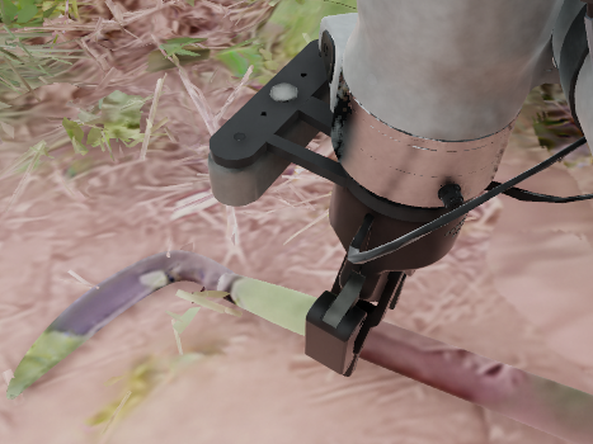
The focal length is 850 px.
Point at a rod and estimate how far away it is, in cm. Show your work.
Location: (479, 378)
Edges: (486, 408), (504, 363)
Apparent size = √((504 − 486)² + (408 − 363)²) = 48 px
Physical size ≈ 3.0 cm
Distance = focal length × physical size ÷ apparent size = 850 × 3.0 ÷ 48 = 53.1 cm
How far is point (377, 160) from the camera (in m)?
0.394
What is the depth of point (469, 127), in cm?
37.2
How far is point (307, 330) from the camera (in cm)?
47.5
